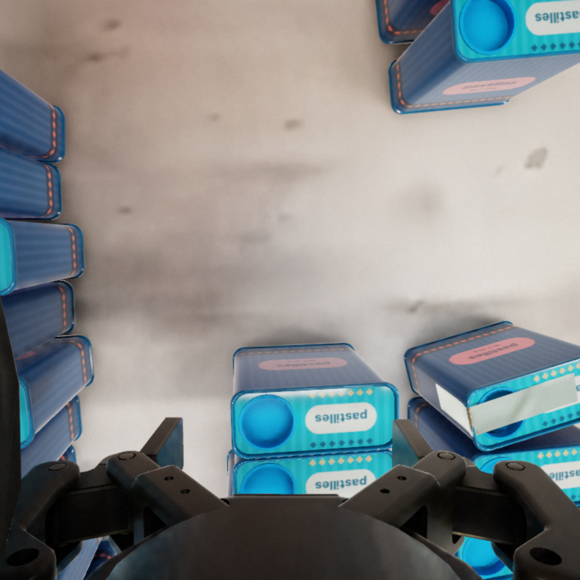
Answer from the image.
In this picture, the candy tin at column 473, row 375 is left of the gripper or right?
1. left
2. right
2
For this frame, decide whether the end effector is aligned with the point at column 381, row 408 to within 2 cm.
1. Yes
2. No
2
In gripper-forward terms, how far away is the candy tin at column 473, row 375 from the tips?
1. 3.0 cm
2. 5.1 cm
2
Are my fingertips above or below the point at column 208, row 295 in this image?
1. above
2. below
2
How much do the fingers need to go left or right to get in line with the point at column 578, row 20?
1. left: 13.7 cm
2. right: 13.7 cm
2
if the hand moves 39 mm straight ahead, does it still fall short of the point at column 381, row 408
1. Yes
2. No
2
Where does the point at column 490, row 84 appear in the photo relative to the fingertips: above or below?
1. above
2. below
1
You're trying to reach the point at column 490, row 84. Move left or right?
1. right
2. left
1
